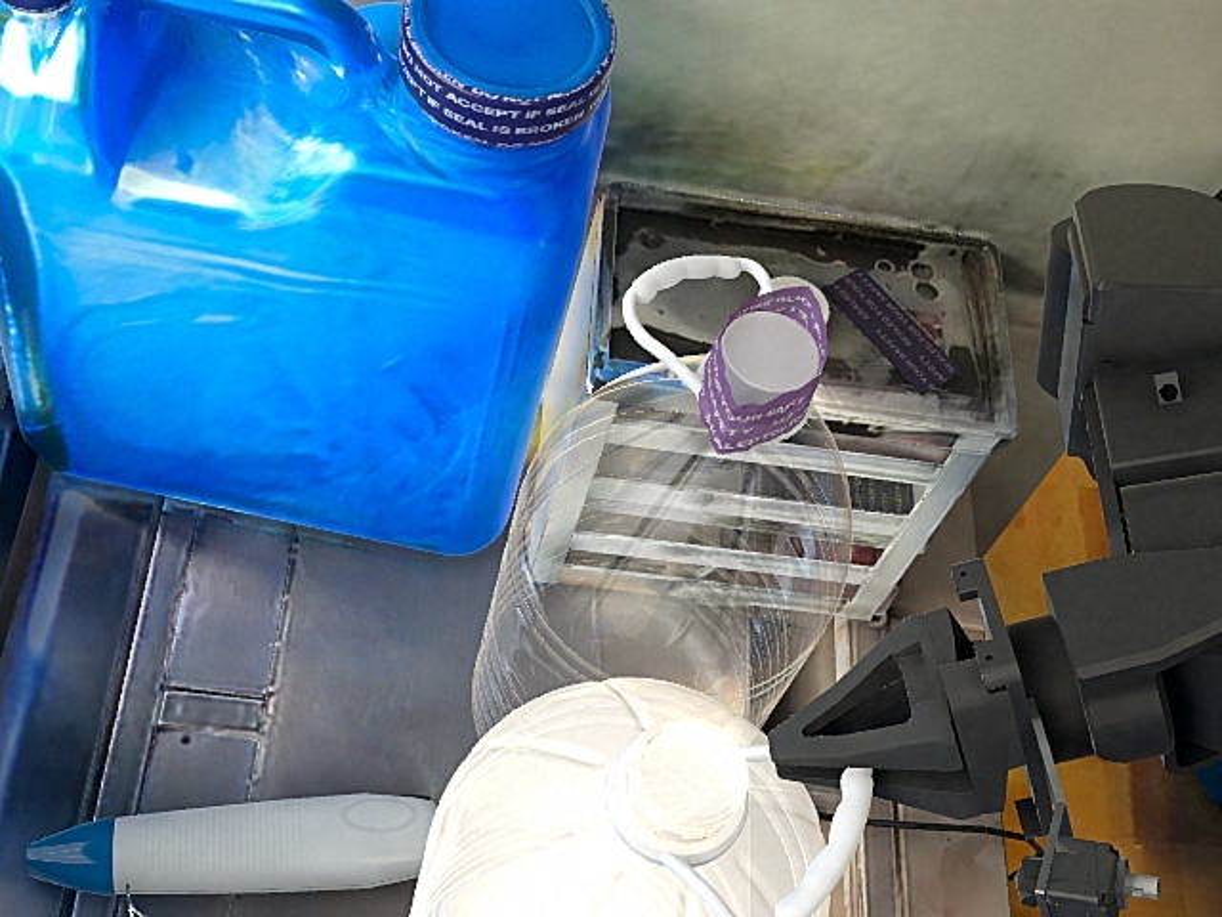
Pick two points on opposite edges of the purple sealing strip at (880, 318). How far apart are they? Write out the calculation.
Actual size ≈ 9.5 cm
Opposite edges: (842, 278), (941, 383)
Size in the image = √((941 - 842)² + (383 - 278)²) = 144 px
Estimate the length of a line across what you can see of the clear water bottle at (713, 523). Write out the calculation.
Actual size ≈ 17.7 cm
Opposite edges: (525, 475), (849, 559)
Size in the image = √((849 - 525)² + (559 - 475)²) = 335 px
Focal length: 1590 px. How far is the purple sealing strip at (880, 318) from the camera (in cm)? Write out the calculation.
Depth = focal length × actual size / size in the image = 1590 × 9.5 / 144 = 104.9 cm
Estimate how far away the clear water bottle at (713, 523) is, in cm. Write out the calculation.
Depth = focal length × actual size / size in the image = 1590 × 17.7 / 335 = 84.0 cm
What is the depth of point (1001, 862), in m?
1.095
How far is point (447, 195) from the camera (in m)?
0.841
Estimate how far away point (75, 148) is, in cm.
82.5
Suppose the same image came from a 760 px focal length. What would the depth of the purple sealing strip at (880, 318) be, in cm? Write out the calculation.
Depth = focal length × actual size / size in the image = 760 × 9.5 / 144 = 50.1 cm
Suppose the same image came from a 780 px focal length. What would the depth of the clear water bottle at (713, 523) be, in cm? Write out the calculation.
Depth = focal length × actual size / size in the image = 780 × 17.7 / 335 = 41.2 cm
